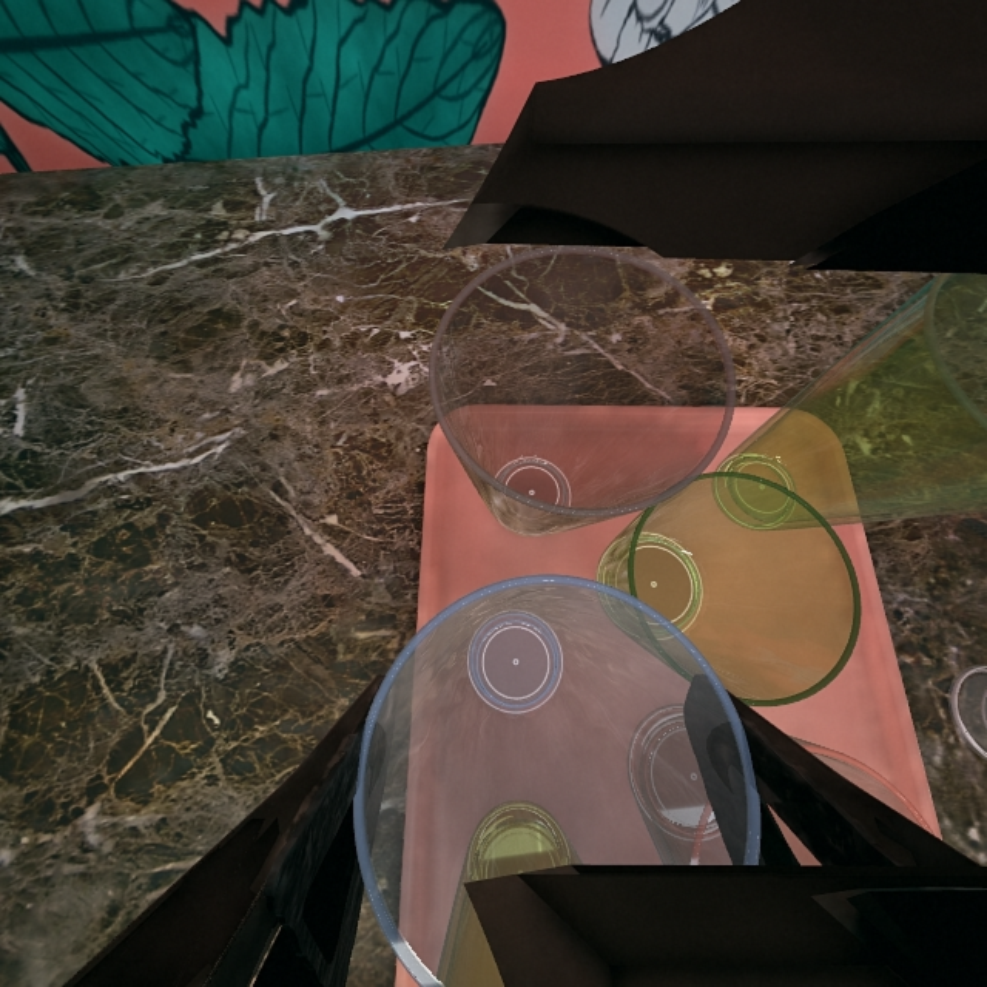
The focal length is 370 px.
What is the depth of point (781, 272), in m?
0.288
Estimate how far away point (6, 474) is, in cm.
24.4
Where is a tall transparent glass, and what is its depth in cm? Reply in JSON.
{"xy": [543, 378], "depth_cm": 16.4}
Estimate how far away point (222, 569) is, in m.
0.228
